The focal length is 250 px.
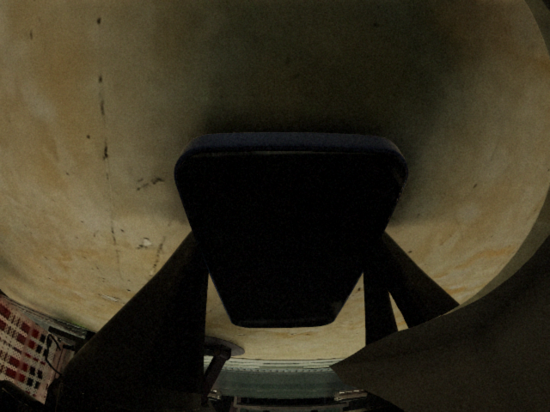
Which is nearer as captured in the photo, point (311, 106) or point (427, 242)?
point (311, 106)

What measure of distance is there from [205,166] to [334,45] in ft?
0.17

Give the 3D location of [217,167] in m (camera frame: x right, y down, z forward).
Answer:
(-0.016, -0.010, 0.068)

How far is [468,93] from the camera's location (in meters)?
0.07

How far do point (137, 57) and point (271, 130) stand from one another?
2.02 inches

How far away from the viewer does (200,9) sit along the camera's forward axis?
5.4 centimetres

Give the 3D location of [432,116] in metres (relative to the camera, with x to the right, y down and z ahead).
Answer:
(0.055, -0.032, 0.074)

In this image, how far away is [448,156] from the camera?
8.4 cm

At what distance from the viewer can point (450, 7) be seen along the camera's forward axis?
47 millimetres

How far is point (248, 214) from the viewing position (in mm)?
81

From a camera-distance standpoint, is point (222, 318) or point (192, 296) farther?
point (222, 318)

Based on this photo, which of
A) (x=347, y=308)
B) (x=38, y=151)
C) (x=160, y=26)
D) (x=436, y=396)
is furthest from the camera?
(x=347, y=308)

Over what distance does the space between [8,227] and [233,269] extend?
205 millimetres

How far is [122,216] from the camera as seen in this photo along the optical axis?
4.42 inches

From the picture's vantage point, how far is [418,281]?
0.07 m

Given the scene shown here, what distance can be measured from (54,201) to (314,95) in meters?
0.14

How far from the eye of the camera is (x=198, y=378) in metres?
0.08
